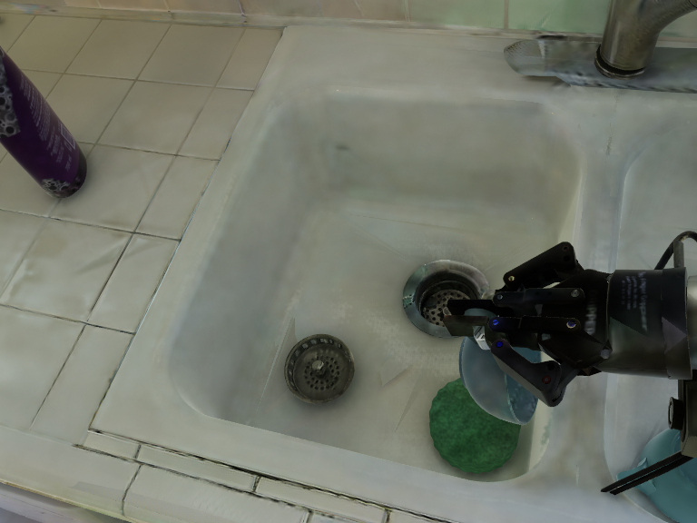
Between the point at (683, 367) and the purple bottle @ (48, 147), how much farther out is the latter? 260 millimeters
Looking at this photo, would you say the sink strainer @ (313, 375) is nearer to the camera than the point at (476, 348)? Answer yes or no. No
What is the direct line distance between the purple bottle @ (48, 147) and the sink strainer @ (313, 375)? 386 millimeters
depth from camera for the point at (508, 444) 668 millimeters
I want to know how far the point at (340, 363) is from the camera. 774 millimeters
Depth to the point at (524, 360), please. 463 millimeters
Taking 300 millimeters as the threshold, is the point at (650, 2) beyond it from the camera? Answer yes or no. Yes
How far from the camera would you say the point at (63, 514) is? 683 millimeters
